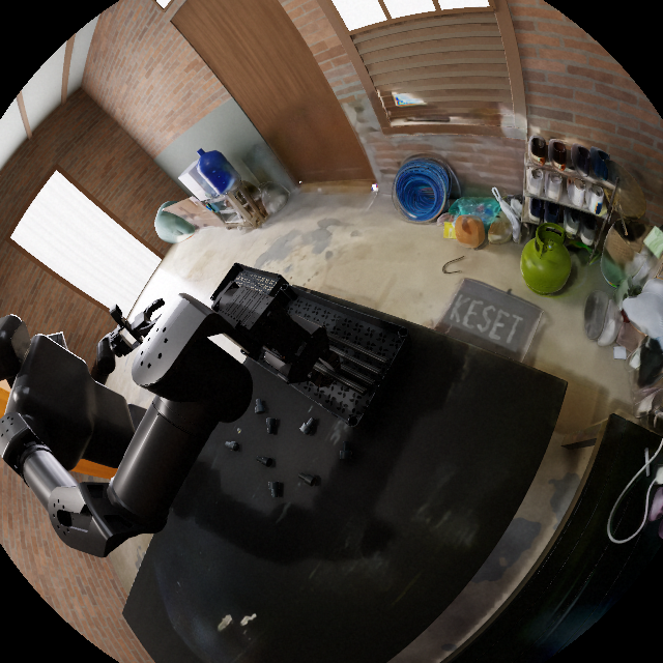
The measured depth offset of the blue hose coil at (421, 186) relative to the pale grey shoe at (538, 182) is 76.9 cm.
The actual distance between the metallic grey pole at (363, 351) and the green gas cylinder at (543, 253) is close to 103.9 cm.
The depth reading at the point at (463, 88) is 81.8 cm.
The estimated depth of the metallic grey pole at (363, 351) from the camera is 49.9 cm.
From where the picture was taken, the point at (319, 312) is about 59.8 cm away.
